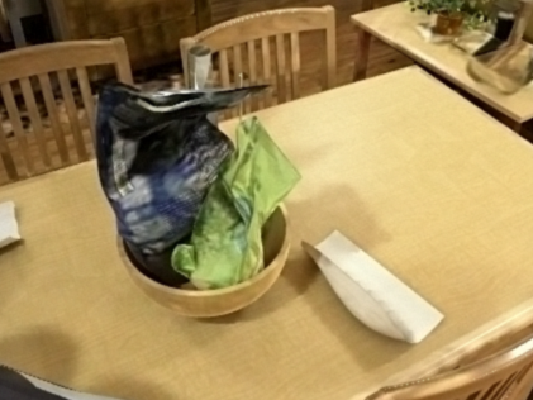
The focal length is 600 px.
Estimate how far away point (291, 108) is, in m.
1.47
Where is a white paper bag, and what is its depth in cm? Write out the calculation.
Location: (348, 267)
Edge pixels: (308, 243), (424, 336)
Size in pixels = √((424 − 308)² + (336 − 243)²) = 149 px
Physical size ≈ 24.1 cm
Distance from the camera = focal length × physical size ÷ size in pixels = 600 × 24.1 ÷ 149 = 97.0 cm
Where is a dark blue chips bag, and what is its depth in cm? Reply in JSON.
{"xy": [147, 177], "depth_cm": 91.6}
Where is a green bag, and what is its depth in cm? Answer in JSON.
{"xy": [224, 257], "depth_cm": 92.5}
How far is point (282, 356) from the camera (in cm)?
93.0
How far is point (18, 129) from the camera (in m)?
1.52
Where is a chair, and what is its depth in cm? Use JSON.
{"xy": [318, 18], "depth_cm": 169.7}
